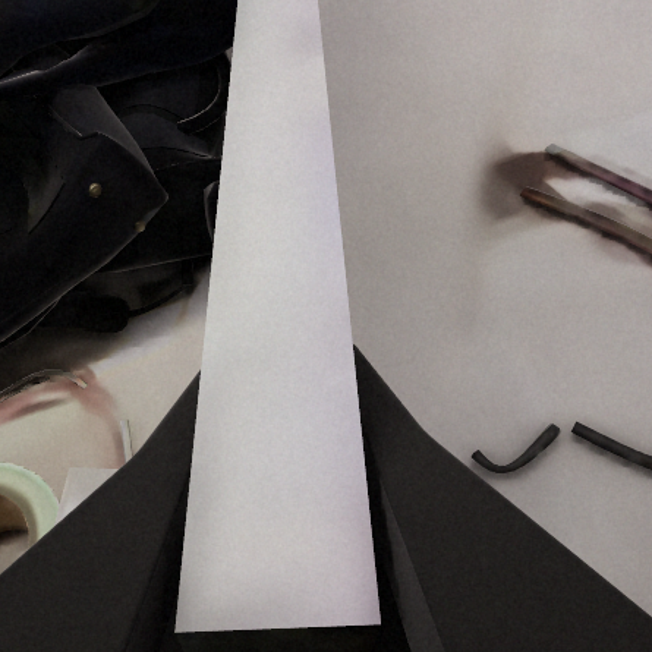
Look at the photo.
(1) What is the true 3D distance from the spot at pixel (353, 547) to the piled handbag seen at (16, 18), in inches? Answer in JSON.
Solution: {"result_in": 18.6}
(2) Which is further off, the spot at pixel (479, 440) or the white board divider seen at (246, 531)? Answer in JSON.
Solution: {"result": "spot at pixel (479, 440)"}
(3) The spot at pixel (353, 547) and the spot at pixel (613, 528): how much farther off is the second one, in inches? Answer in JSON.
Solution: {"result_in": 12.5}
(4) Between the spot at pixel (9, 406) and the spot at pixel (629, 34), which is nearer the lens? Answer in JSON.
Solution: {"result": "spot at pixel (9, 406)"}
(5) I need to know if the spot at pixel (450, 202) is closer than 40 inches to the camera. Answer in JSON.
Solution: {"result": true}
(6) The white board divider seen at (246, 531) to the spot at pixel (500, 400), how far, in inches? Answer in JSON.
Solution: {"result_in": 15.3}
(7) Please tell me the depth of the spot at pixel (500, 400) as seen from the camera. Use inches. Answer in JSON.
Solution: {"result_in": 17.2}
